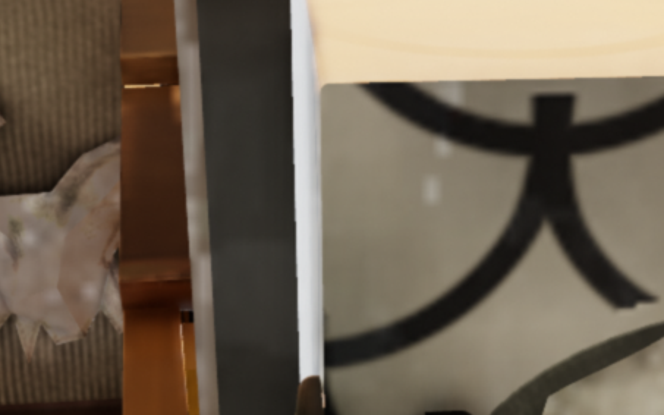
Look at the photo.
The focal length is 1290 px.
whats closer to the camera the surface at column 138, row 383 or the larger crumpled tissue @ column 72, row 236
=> It's the surface at column 138, row 383.
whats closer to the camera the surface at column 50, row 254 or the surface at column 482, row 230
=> It's the surface at column 482, row 230.
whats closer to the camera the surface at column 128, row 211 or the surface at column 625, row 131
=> It's the surface at column 625, row 131.
